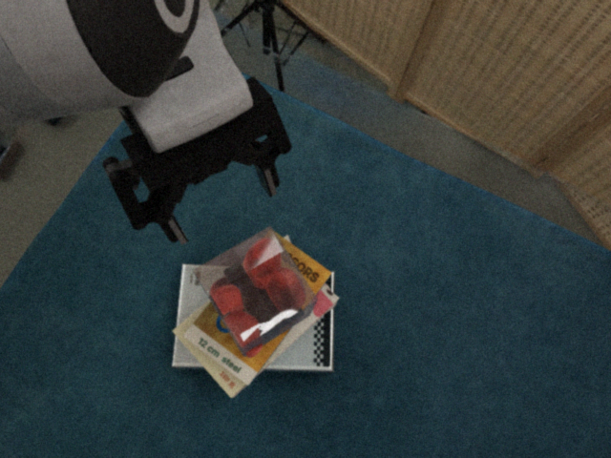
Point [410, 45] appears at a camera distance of 140.1 cm.
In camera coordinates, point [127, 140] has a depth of 29.9 cm.
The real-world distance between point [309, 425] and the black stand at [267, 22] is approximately 101.2 cm.
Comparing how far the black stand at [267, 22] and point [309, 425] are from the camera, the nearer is point [309, 425].
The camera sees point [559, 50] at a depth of 116.2 cm.
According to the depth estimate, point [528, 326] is 67.3 cm from the camera.
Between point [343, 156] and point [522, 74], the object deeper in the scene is point [522, 74].
